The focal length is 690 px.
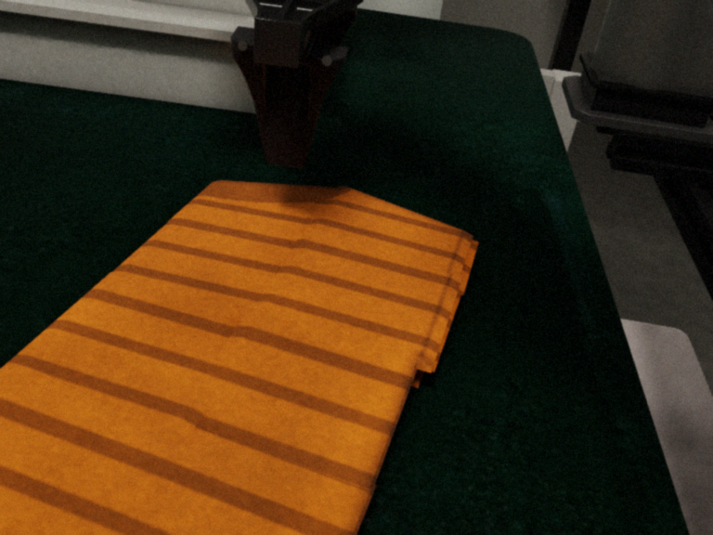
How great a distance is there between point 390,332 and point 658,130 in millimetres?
311

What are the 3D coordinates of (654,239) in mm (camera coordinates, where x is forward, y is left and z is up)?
(1997, -868, 82)

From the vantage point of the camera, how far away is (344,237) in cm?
38.9

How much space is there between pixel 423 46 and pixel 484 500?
59.7cm

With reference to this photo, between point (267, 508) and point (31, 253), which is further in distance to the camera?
point (31, 253)

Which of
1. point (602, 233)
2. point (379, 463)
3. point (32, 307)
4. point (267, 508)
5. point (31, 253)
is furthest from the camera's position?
point (602, 233)

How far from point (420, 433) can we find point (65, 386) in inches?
5.96

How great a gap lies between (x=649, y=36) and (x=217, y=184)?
32.1 centimetres

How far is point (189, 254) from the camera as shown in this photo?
372mm

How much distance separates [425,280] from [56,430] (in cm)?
18.9

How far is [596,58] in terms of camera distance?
528 mm

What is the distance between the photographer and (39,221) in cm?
40.0

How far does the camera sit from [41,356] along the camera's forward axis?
0.982 feet

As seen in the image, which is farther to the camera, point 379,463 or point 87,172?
point 87,172

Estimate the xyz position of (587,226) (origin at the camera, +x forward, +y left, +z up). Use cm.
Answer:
(46.9, -15.8, 2.8)

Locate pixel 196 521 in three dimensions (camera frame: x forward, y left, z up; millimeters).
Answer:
(242, 56, -89)

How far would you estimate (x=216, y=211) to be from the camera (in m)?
0.412

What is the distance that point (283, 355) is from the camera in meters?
0.309

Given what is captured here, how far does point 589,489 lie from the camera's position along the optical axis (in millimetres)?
284

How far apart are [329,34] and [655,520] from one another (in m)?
0.296

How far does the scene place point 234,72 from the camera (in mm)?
543

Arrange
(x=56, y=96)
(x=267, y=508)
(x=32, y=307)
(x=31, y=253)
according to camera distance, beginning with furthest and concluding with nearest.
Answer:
(x=56, y=96), (x=31, y=253), (x=32, y=307), (x=267, y=508)

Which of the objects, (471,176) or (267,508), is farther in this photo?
(471,176)
